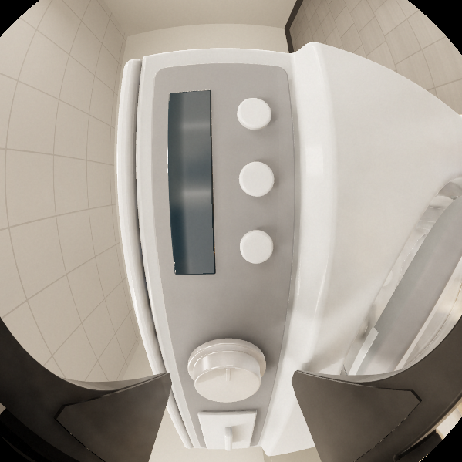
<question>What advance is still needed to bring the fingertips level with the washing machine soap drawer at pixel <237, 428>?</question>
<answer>Roughly 0.9 cm.</answer>
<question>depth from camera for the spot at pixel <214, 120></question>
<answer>Roughly 8.5 cm.</answer>
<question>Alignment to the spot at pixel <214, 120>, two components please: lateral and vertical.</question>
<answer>1.0 cm to the left, 14.0 cm up.</answer>
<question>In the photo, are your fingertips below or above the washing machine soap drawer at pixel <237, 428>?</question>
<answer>Above.</answer>
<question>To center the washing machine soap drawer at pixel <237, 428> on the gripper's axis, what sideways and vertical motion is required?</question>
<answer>0.7 cm to the right, 9.5 cm down.</answer>
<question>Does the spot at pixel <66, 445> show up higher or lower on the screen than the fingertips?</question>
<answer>Lower.</answer>
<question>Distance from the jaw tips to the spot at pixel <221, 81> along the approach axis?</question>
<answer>Roughly 1.4 cm.</answer>
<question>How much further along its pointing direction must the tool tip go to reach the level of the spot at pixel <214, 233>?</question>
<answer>Roughly 1.3 cm.</answer>
